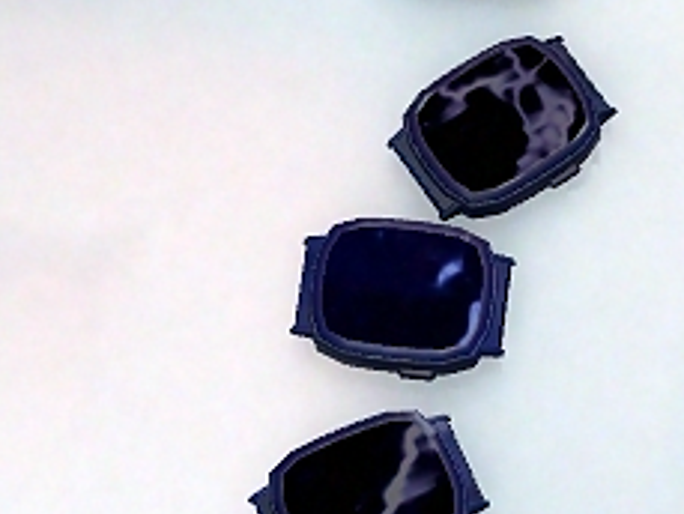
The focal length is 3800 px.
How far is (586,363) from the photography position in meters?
1.031

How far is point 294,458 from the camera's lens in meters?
1.010

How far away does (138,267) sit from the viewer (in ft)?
3.438

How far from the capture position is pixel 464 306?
102.3cm

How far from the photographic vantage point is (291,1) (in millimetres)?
1075

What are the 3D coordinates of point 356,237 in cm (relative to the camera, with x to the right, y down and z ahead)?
(0.4, -0.5, 103.2)

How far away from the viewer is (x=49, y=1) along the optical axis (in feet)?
3.540

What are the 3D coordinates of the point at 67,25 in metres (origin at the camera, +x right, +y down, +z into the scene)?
(-0.077, -0.065, 1.076)

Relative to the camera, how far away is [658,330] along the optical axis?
3.391 feet

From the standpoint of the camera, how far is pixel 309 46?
1070mm

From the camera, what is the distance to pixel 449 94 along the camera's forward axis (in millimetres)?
1046
